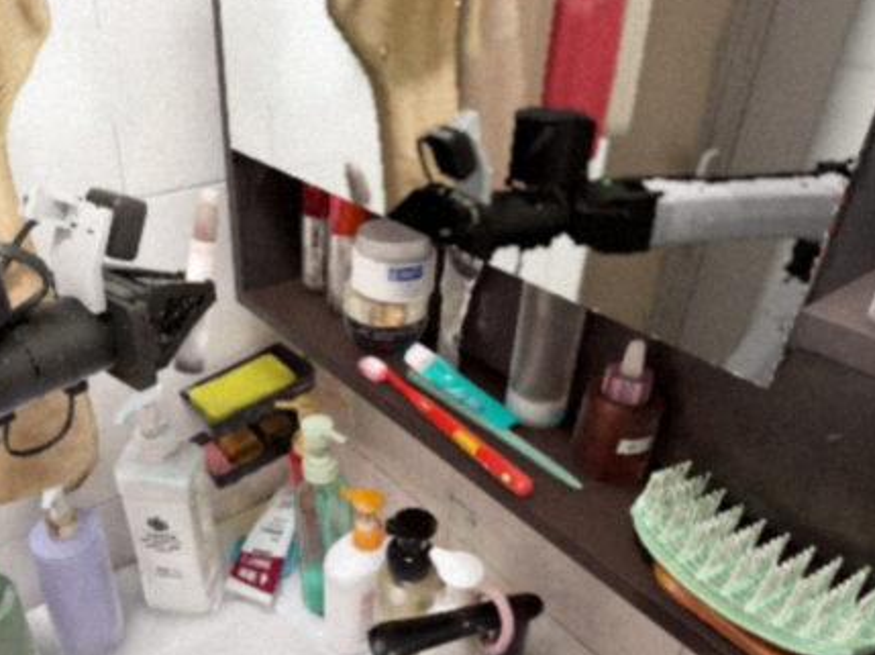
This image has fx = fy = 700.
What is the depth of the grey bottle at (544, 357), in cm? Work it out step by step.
Real size ≈ 4.2 cm
Edges: (514, 351), (574, 363)
Size in the image = √((574 - 514)² + (363 - 351)²) = 61 px
Depth = focal length × real size / size in the image = 700 × 4.2 / 61 = 48.2 cm
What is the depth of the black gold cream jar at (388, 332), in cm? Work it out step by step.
Real size ≈ 6.2 cm
Edges: (346, 328), (420, 336)
Size in the image = √((420 - 346)² + (336 - 328)²) = 74 px
Depth = focal length × real size / size in the image = 700 × 6.2 / 74 = 58.6 cm
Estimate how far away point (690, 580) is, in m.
0.368
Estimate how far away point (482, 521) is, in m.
0.696
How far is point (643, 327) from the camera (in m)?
0.336
